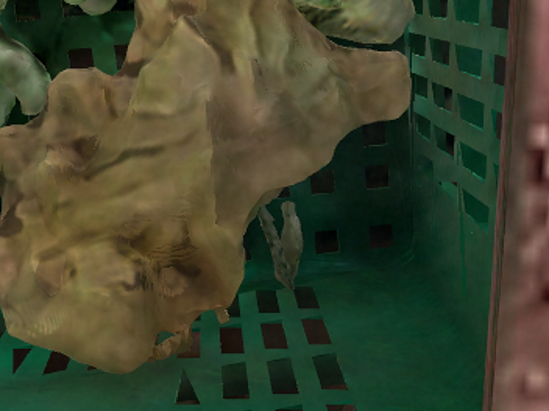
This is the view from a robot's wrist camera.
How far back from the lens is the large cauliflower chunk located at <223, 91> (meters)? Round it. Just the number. 0.35
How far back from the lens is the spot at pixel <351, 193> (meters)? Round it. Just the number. 0.45
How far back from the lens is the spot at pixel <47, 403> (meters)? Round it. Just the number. 0.34
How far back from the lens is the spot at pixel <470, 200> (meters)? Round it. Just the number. 0.36
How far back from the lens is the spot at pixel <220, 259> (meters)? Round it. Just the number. 0.36
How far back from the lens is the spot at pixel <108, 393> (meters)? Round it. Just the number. 0.34
